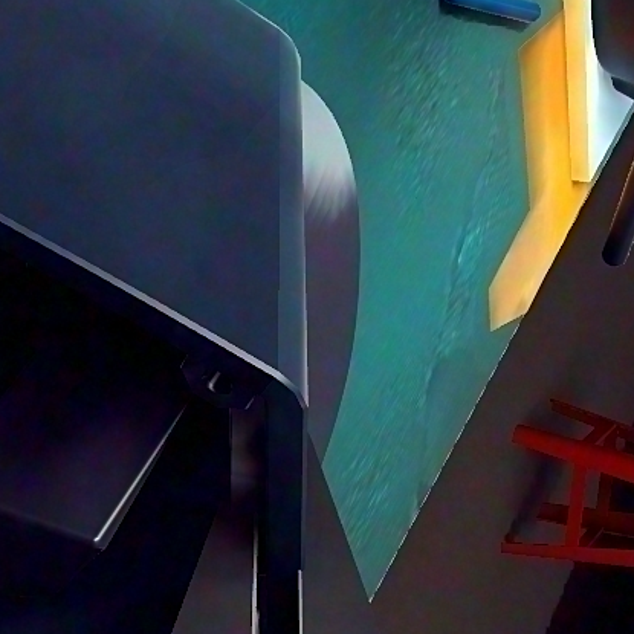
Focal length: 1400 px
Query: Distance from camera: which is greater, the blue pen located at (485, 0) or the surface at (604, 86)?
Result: The surface at (604, 86)
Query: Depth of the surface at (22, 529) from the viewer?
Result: Approximately 0.164 m
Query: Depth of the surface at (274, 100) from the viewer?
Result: Approximately 0.138 m
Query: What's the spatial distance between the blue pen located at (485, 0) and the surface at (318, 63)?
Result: Approximately 0.120 m
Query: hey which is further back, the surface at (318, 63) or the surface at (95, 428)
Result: The surface at (318, 63)
